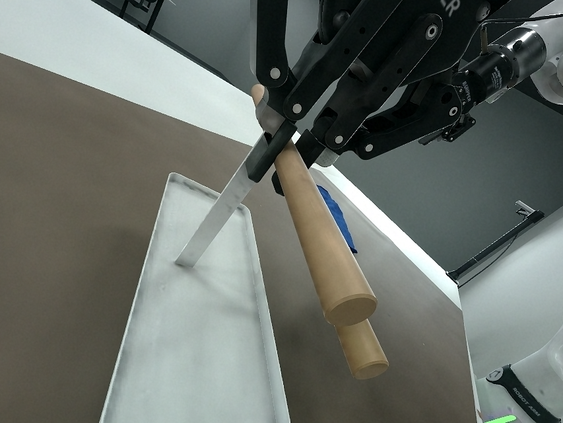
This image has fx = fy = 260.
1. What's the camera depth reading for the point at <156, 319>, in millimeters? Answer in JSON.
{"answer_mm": 167}
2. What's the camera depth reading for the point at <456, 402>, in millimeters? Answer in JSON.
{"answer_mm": 453}
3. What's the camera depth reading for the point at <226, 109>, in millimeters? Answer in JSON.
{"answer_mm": 1004}
